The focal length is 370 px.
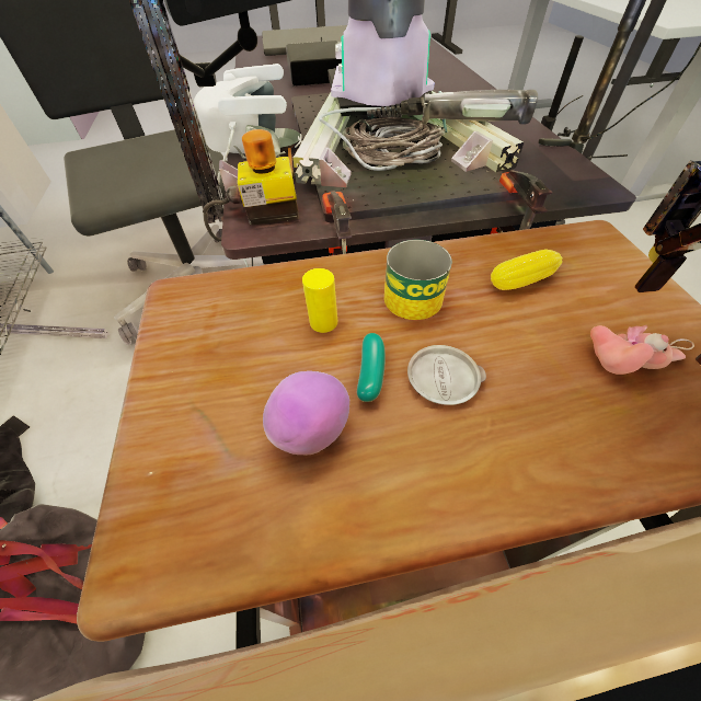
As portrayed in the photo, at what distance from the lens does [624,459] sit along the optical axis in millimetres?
297

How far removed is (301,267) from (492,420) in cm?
27.4

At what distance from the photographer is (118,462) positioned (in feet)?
0.995

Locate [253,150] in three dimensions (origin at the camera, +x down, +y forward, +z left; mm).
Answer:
(-252, 472, 122)

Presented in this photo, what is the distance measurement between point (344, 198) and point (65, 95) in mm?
1215

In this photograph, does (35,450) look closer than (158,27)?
No

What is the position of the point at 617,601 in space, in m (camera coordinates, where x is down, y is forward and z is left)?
(0.103, 0.153, -0.109)

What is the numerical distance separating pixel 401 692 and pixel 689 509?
452 millimetres

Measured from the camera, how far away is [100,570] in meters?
0.256

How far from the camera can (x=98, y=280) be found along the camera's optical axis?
1.610 meters

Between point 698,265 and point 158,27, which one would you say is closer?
point 158,27

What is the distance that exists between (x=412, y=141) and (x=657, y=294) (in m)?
0.389

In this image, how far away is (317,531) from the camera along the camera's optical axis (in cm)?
26.8

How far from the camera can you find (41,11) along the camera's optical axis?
1.024 metres

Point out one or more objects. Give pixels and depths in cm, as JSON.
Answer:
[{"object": "yellow cylinder", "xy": [318, 298], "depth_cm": 34.8}, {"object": "yellow emergency stop box", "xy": [276, 197], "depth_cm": 50.1}, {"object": "purple ball toy", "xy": [297, 417], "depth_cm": 26.6}, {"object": "coiled cable", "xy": [363, 126], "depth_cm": 62.1}, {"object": "pink toy", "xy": [615, 348], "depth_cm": 33.3}]

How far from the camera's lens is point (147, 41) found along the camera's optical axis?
437 millimetres

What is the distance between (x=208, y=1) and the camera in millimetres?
431

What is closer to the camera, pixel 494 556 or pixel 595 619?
pixel 595 619
